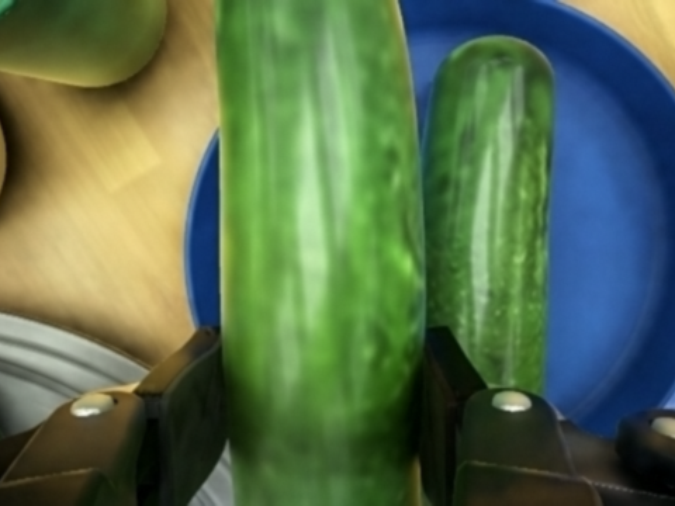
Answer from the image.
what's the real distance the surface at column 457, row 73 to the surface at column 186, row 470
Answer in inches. 5.0in.
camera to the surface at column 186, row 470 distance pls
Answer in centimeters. 7.9cm.
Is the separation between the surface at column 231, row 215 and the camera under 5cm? No.
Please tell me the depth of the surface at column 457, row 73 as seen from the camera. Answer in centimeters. 14.5cm.
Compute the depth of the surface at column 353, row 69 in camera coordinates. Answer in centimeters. 7.9cm.
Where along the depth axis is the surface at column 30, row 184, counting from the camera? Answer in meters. 0.190m.
